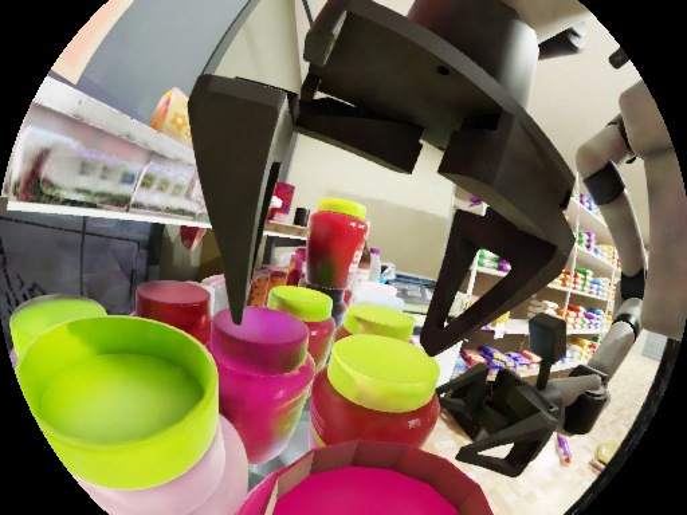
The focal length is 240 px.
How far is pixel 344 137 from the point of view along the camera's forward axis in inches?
3.25

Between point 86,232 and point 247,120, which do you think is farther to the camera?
point 86,232

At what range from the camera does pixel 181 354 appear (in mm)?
94

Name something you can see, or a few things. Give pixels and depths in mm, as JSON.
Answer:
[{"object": "red jar", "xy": [329, 255], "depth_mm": 378}]

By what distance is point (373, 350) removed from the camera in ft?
0.585

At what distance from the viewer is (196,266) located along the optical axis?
908mm

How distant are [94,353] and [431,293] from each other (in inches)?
43.92

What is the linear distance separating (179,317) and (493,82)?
0.253 metres

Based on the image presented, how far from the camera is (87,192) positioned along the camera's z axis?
0.082m

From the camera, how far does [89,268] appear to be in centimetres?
27.4

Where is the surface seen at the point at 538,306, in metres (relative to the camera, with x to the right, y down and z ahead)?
(1.292, 0.324, 1.200)

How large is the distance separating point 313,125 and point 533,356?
71.68 inches

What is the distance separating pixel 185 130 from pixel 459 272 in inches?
8.77

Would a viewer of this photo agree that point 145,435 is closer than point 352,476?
Yes

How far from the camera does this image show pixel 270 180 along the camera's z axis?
8.6cm

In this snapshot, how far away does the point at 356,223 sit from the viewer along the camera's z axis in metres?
0.384

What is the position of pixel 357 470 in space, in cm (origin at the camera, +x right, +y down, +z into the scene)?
(0.7, 9.9, 8.1)

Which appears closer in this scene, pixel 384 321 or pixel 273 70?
pixel 384 321
